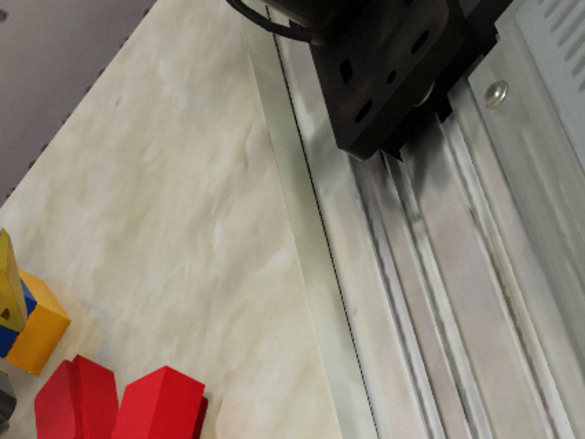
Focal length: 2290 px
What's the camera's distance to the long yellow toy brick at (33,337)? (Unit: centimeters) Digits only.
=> 109.1
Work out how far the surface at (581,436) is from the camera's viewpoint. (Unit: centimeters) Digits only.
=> 70.2
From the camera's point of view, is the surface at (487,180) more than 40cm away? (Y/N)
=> Y
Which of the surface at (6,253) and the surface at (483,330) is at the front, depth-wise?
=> surface at (483,330)
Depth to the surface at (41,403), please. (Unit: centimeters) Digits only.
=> 100.9
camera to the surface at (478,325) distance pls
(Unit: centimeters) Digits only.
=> 78.4
